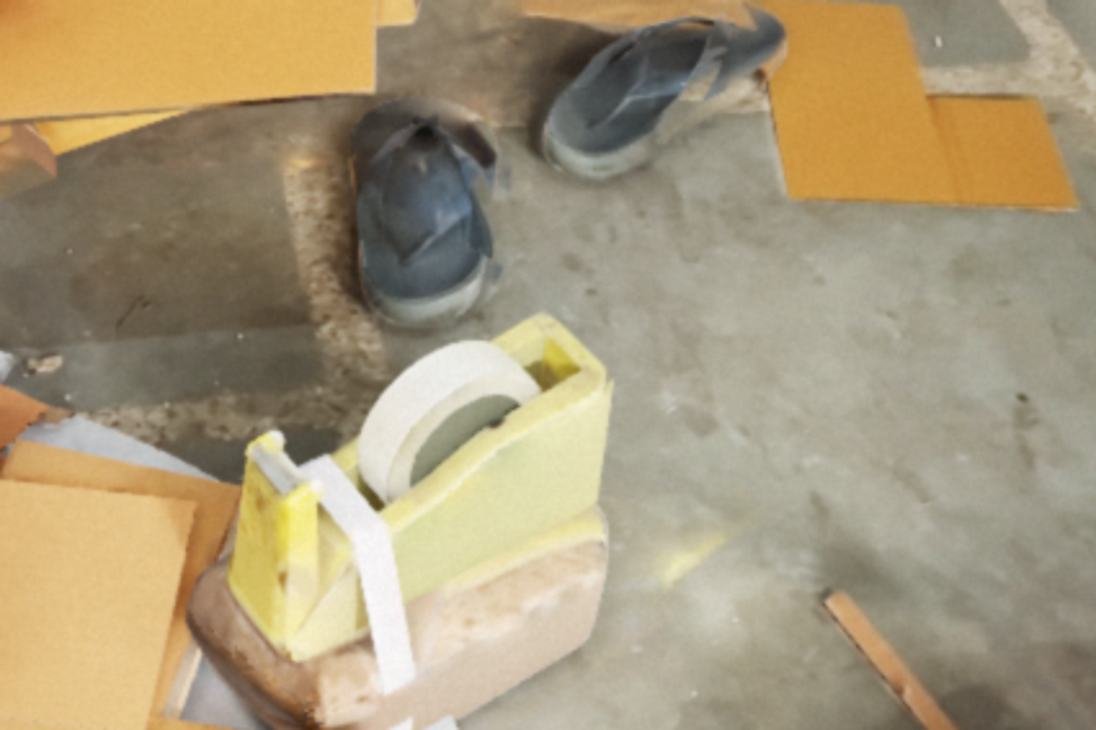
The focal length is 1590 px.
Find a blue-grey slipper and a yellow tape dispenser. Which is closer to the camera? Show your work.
Blue-grey slipper: at (584, 140), depth ~ 141.9 cm
Yellow tape dispenser: at (447, 522), depth ~ 94.7 cm
Depths: 94.7 < 141.9
Answer: yellow tape dispenser
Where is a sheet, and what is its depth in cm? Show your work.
Location: (986, 145)
Opposite edges: (768, 98), (1041, 107)
Size in the image = sqrt((1041 - 768)**2 + (107 - 98)**2) = 273 px
True size ~ 27.7 cm
Depth = focal length * true size / size in the image = 1590 * 27.7 / 273 = 161.3 cm
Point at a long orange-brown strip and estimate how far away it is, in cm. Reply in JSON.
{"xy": [927, 718], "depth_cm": 108.6}
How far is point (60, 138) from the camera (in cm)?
136.9
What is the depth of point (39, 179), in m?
1.343
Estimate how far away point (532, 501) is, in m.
0.991
